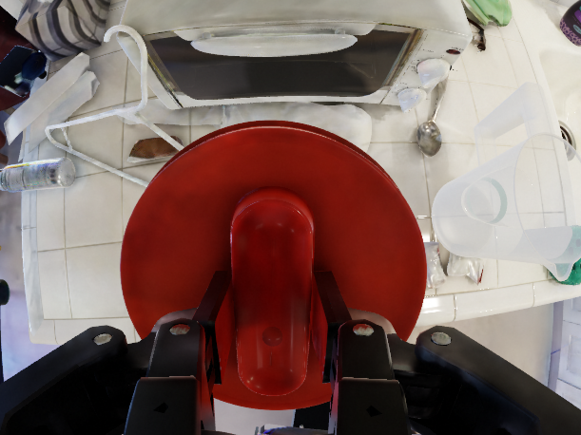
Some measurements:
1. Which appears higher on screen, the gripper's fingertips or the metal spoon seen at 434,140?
The metal spoon seen at 434,140
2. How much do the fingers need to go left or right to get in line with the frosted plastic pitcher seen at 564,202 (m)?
Right 0.331 m
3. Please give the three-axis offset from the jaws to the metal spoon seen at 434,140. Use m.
Right 0.230 m, up 0.058 m, forward 0.367 m
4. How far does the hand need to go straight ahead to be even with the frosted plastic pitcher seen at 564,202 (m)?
0.184 m
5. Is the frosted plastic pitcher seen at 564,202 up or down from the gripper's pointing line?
Up
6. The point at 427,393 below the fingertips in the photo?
Yes
